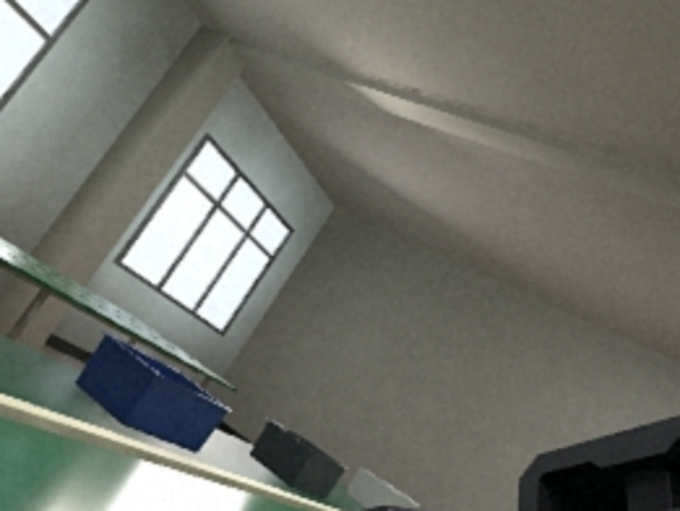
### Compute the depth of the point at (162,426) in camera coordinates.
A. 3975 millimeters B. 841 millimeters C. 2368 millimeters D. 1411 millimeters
D.

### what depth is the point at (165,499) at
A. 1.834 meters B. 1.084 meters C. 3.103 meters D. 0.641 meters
B.

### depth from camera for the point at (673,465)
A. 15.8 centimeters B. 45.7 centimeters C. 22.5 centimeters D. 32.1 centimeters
A.

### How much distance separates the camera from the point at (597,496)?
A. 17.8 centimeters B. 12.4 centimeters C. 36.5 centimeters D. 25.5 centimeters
A.

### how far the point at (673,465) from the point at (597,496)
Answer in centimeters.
2.6 centimeters

